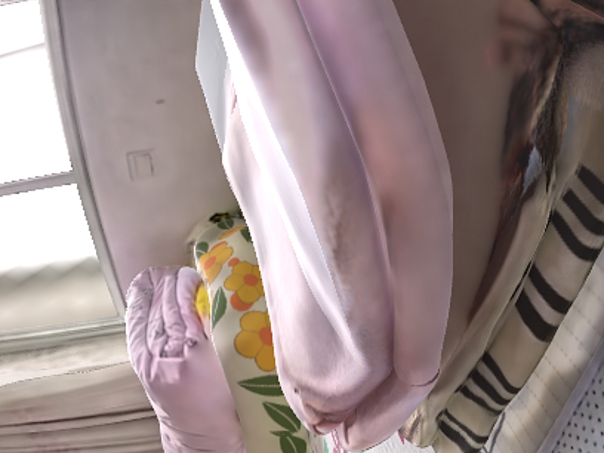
How far does the camera sit from point (270, 283) in m? Number only.
0.346
Find the distance between the pink folded quilt at (185, 425) and the camera. Give it in m. Number only.
1.106
How much distance separates the camera from point (175, 298) in m? Number only.
1.204
